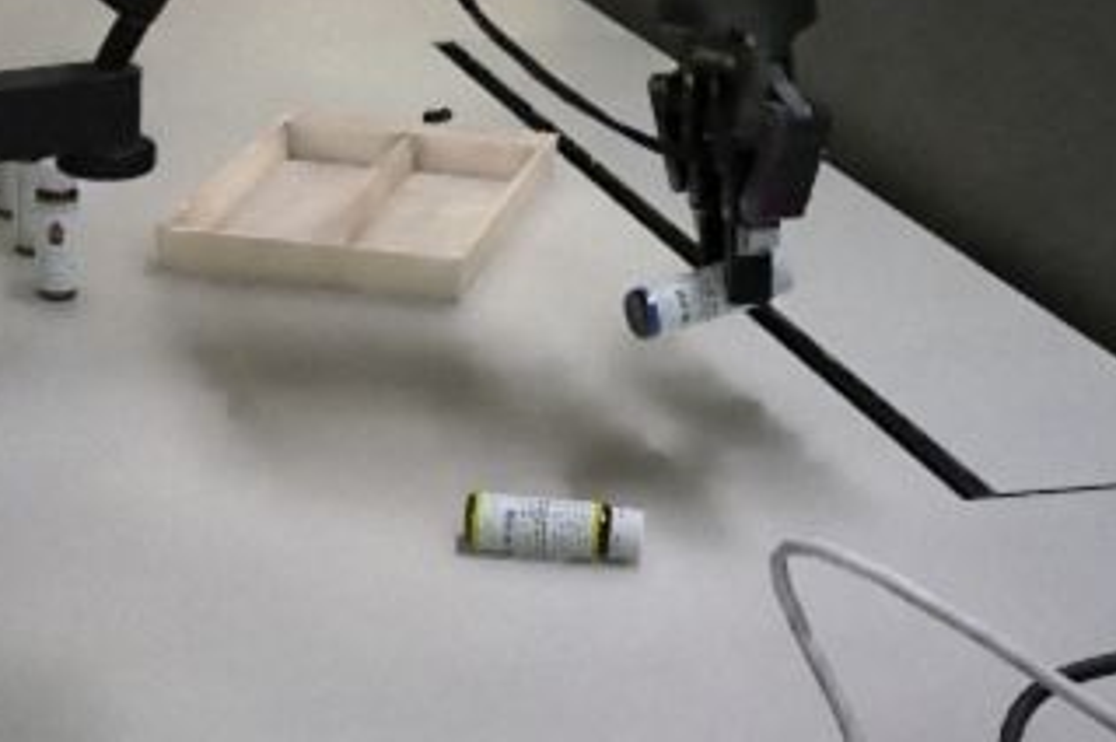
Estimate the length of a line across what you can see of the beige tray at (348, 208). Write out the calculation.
Real size ≈ 19.8 cm
Edge pixels: (199, 189), (521, 220)
Size in pixels = sqrt((521 - 199)^2 + (220 - 189)^2) = 323 px
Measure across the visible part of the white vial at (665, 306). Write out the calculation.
Real size ≈ 4.7 cm
Edge pixels: (626, 319), (724, 288)
Size in pixels = sqrt((724 - 626)^2 + (319 - 288)^2) = 103 px
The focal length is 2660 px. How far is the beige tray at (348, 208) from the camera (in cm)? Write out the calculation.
Depth = focal length * real size / size in pixels = 2660 * 19.8 / 323 = 163.1 cm
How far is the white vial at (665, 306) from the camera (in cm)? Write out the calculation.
Depth = focal length * real size / size in pixels = 2660 * 4.7 / 103 = 121.4 cm
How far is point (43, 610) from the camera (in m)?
1.107
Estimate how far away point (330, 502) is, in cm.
122.7
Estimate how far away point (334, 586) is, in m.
1.140
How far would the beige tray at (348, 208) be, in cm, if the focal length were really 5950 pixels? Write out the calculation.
Depth = focal length * real size / size in pixels = 5950 * 19.8 / 323 = 364.7 cm
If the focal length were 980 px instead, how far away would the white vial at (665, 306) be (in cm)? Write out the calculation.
Depth = focal length * real size / size in pixels = 980 * 4.7 / 103 = 44.7 cm
